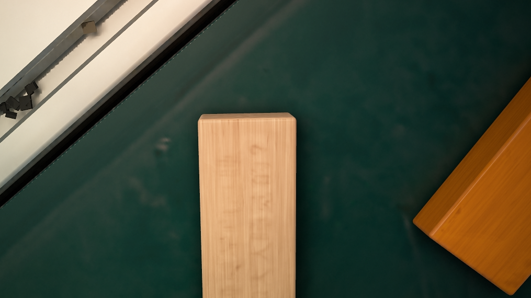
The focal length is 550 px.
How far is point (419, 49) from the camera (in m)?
0.146
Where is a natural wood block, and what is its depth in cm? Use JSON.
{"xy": [253, 247], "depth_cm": 14.1}
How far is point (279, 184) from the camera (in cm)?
13.8
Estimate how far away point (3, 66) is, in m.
0.148
